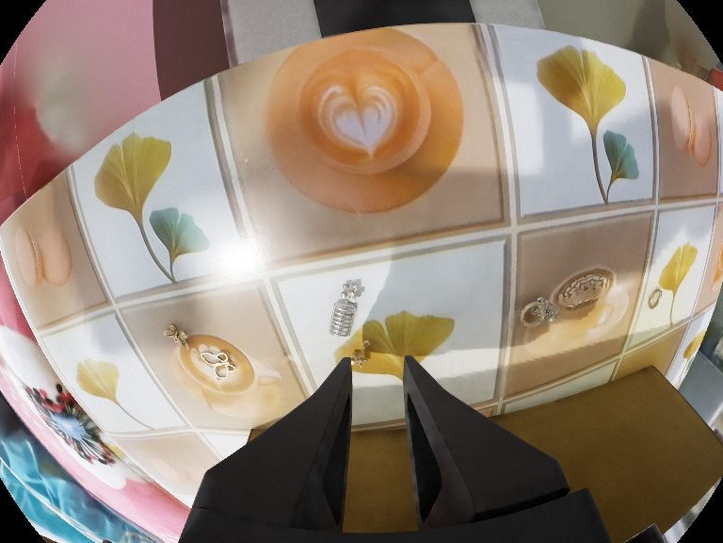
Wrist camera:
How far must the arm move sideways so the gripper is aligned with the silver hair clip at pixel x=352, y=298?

Left 10 millimeters.

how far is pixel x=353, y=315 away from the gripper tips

Approximately 24 millimeters.

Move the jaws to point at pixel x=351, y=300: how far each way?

Left 11 millimeters / up 25 millimeters.

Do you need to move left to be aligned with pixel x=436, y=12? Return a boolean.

False

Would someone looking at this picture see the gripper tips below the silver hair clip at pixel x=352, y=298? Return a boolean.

True.

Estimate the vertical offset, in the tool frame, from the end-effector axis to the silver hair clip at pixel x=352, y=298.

Up 26 millimeters.

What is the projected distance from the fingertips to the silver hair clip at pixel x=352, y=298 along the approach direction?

Approximately 11 millimeters.

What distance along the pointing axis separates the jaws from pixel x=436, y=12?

Approximately 268 millimeters.

